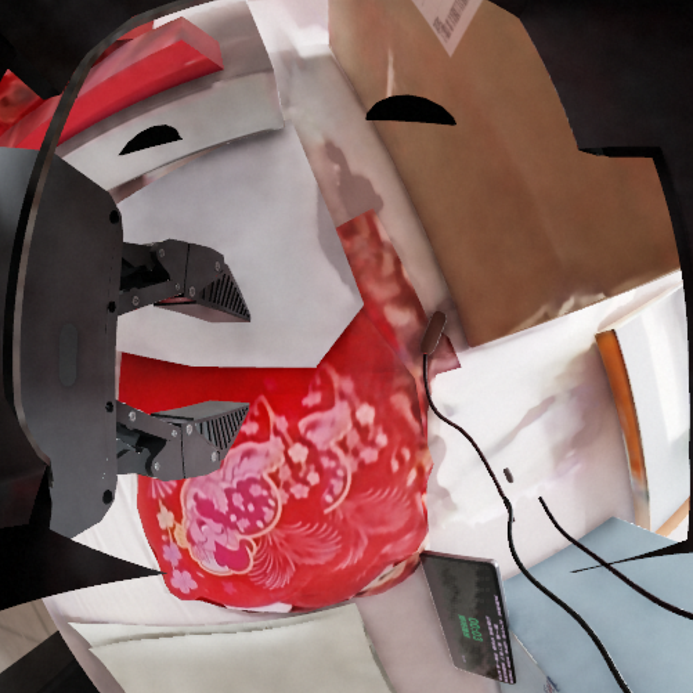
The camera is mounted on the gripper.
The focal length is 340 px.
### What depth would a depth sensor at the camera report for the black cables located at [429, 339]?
24.3 cm

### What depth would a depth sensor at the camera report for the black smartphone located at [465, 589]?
19.4 cm

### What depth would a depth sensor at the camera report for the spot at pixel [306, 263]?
24.7 cm

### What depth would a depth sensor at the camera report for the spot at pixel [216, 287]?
15.7 cm

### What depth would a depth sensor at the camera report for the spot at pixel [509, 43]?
8.9 cm

